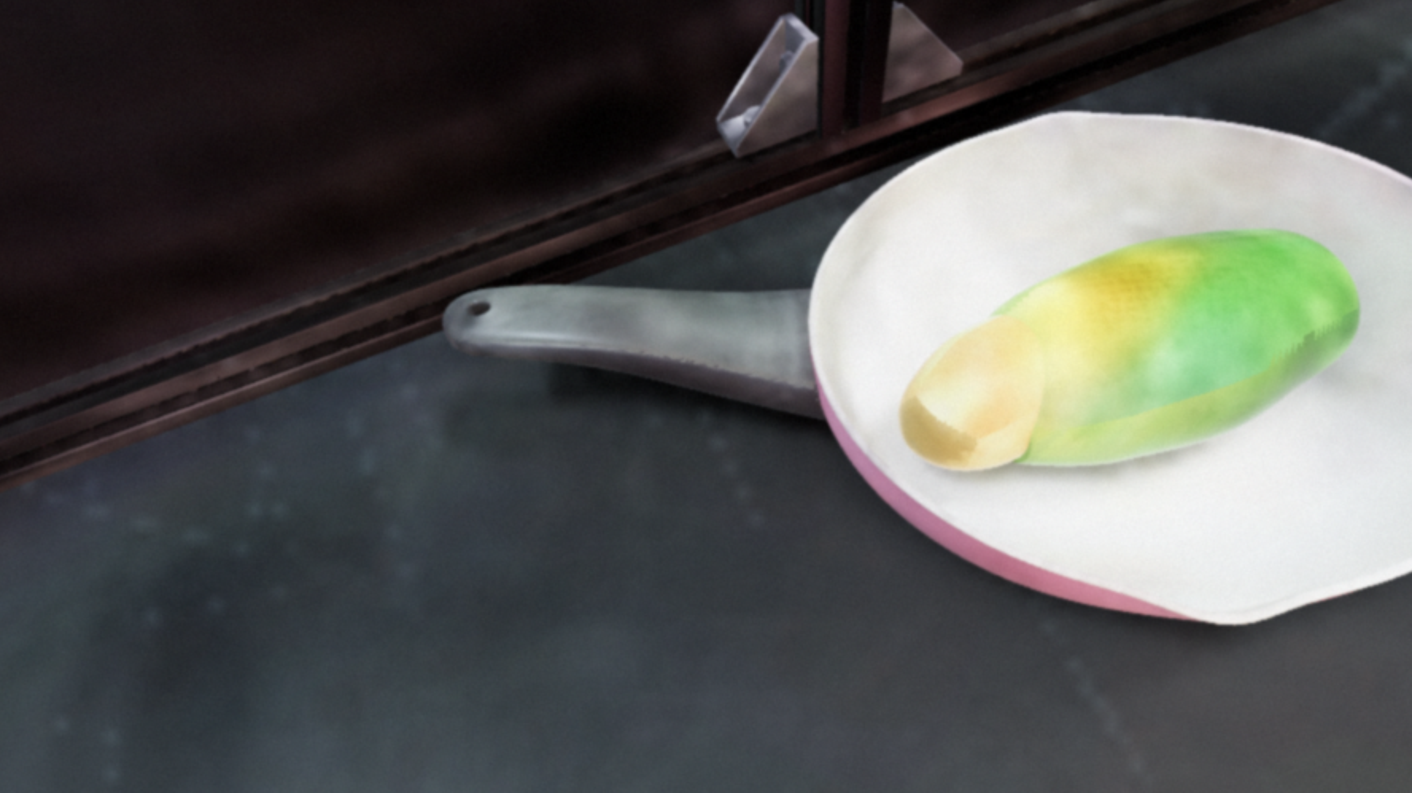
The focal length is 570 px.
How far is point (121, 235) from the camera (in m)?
0.165
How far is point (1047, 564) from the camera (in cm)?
9.0
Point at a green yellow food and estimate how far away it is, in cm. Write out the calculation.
Pixel: (1102, 344)
Edges: (1102, 254), (1152, 454)
Span in the image = sqrt((1152 - 1102)**2 + (454 - 254)**2) = 206 px
Actual span ~ 4.0 cm
Depth = focal length * actual span / span in the image = 570 * 4.0 / 206 = 11.1 cm
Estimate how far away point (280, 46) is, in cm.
14.2
